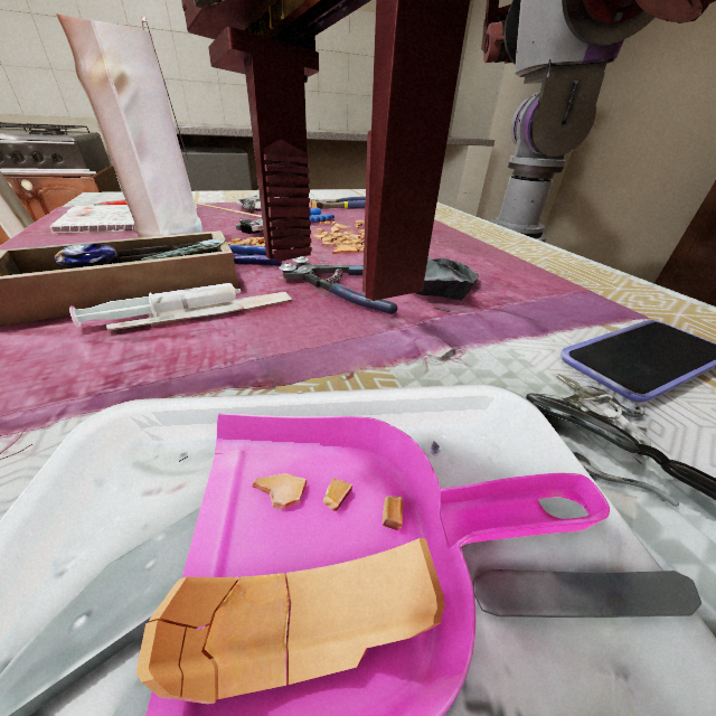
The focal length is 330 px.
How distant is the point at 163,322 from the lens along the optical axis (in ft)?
1.083

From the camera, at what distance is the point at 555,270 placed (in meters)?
0.524

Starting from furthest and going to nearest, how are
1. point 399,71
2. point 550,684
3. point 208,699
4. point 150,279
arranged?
point 150,279
point 550,684
point 208,699
point 399,71

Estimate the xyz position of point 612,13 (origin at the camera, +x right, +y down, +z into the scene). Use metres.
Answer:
(0.408, -0.551, 0.530)

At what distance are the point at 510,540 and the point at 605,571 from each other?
41 mm

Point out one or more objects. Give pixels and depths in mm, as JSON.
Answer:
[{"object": "white spiral notebook", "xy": [99, 214], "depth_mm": 621}, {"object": "flat grey strip", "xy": [574, 595], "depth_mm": 143}, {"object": "tall pinkish-white column", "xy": [141, 170], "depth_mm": 444}]

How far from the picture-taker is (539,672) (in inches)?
5.09

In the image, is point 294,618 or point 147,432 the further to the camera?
point 147,432

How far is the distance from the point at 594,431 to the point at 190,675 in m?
0.243

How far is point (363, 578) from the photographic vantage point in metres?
0.139

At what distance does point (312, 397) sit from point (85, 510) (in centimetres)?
13.4

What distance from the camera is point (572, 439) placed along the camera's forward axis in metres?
0.235

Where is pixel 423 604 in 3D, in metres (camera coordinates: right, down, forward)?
(0.024, 0.092, 0.124)

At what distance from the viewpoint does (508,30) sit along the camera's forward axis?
2.592 feet

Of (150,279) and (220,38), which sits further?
(150,279)

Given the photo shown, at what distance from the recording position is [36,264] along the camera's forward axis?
37.1 cm

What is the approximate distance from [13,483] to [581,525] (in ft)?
0.970

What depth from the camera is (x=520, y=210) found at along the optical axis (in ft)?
2.712
